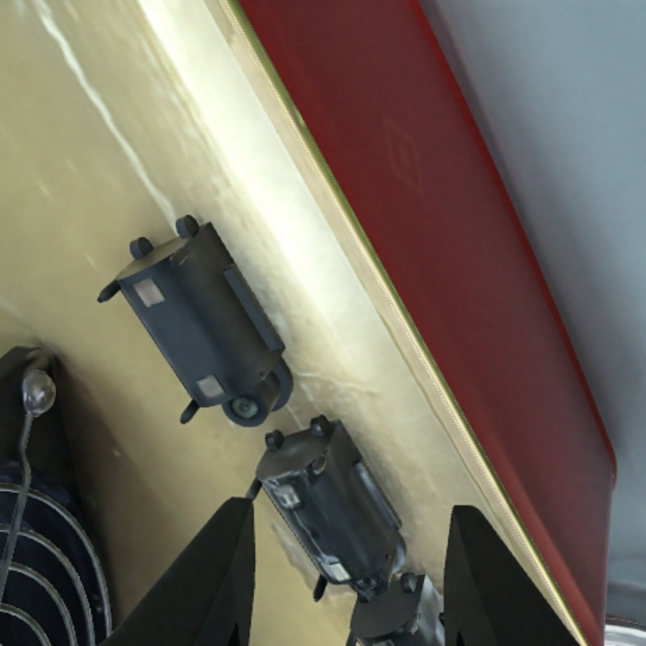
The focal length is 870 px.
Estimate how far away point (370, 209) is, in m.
0.136
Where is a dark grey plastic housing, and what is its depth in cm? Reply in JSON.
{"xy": [321, 461], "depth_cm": 14.7}
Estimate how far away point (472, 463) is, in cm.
15.4
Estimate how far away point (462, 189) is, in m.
0.171
